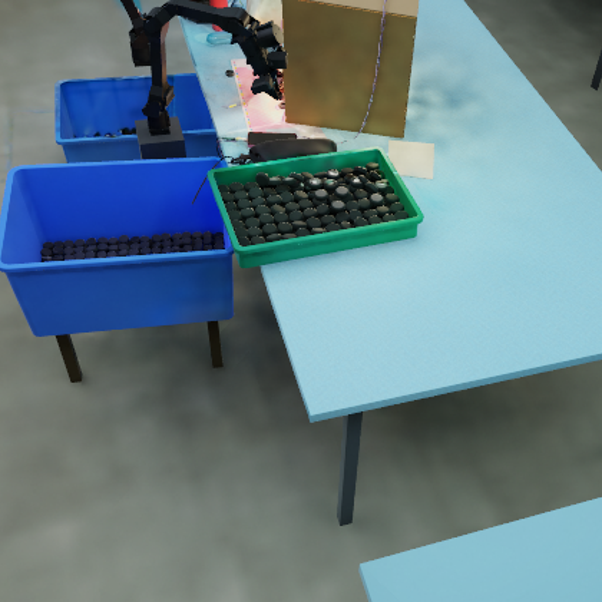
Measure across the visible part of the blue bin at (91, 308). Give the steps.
True size ~ 53.3 cm
Edges: (108, 162), (117, 329)
Apparent size = sqrt((117 - 108)**2 + (329 - 162)**2) = 167 px
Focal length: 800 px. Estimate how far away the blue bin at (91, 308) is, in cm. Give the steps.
Distance = focal length * true size / apparent size = 800 * 53.3 / 167 = 255.3 cm
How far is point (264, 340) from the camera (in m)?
2.928
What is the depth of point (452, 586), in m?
1.655
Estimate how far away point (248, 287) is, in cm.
310.2
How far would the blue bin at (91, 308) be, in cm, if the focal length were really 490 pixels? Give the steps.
Distance = focal length * true size / apparent size = 490 * 53.3 / 167 = 156.4 cm
